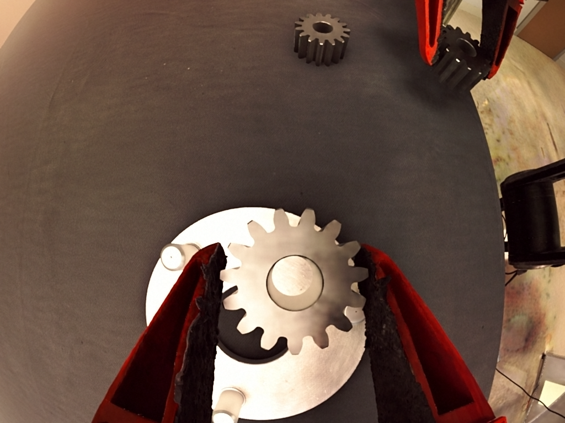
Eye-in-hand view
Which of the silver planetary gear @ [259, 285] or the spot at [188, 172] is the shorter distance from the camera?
The silver planetary gear @ [259, 285].
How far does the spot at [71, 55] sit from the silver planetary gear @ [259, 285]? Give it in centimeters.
35.3 centimeters.
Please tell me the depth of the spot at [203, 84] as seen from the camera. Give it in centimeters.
16.8 centimeters.
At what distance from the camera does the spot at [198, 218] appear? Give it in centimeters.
15.0 centimeters.
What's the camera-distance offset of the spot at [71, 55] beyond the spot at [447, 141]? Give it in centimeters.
2.5 centimeters.
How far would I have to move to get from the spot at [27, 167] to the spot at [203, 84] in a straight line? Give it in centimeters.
21.2 centimeters.
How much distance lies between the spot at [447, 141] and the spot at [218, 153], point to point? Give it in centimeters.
17.2 centimeters.
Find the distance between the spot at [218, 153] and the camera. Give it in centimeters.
15.8 centimeters.
